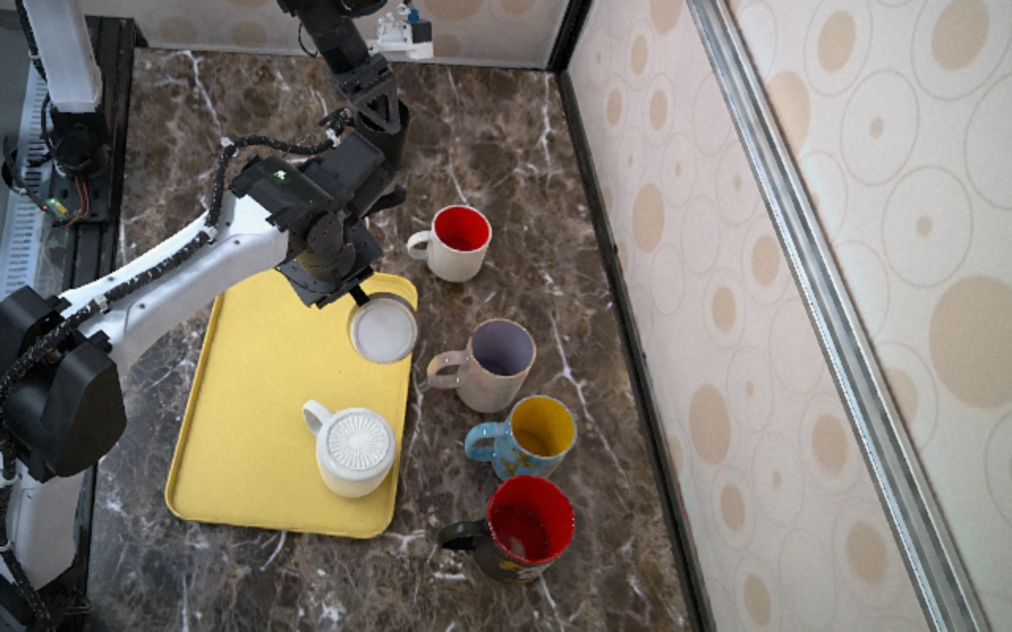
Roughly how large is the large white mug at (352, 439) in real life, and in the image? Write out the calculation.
Real size ≈ 10.5 cm
Edge pixels: (344, 409), (368, 492)
Size in pixels = √((368 − 344)² + (492 − 409)²) = 86 px
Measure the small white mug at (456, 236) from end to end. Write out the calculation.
Real size ≈ 11.1 cm
Edge pixels: (431, 271), (476, 210)
Size in pixels = √((476 − 431)² + (271 − 210)²) = 76 px
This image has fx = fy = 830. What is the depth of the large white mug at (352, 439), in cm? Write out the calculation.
Distance from the camera = focal length × real size ÷ size in pixels = 830 × 10.5 ÷ 86 = 101.3 cm
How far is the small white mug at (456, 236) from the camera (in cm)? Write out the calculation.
Distance from the camera = focal length × real size ÷ size in pixels = 830 × 11.1 ÷ 76 = 121.2 cm
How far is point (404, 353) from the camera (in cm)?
91.5
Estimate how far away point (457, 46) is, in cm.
149.6
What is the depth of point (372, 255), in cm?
88.3
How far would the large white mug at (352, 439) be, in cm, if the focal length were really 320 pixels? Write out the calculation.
Distance from the camera = focal length × real size ÷ size in pixels = 320 × 10.5 ÷ 86 = 39.1 cm
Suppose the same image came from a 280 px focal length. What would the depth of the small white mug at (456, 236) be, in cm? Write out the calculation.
Distance from the camera = focal length × real size ÷ size in pixels = 280 × 11.1 ÷ 76 = 40.9 cm
